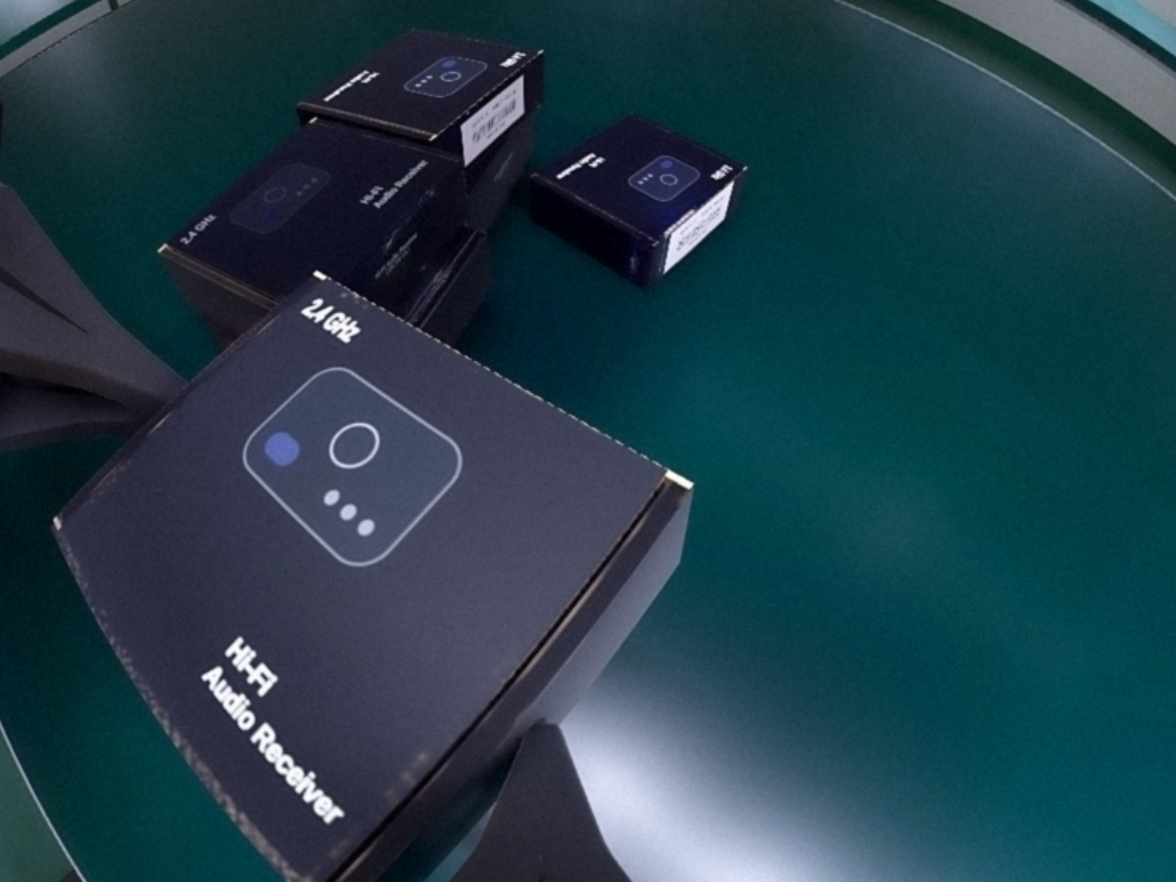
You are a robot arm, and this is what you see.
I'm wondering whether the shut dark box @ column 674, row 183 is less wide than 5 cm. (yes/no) No.
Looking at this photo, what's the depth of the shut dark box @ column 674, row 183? Roughly 36.3 cm.
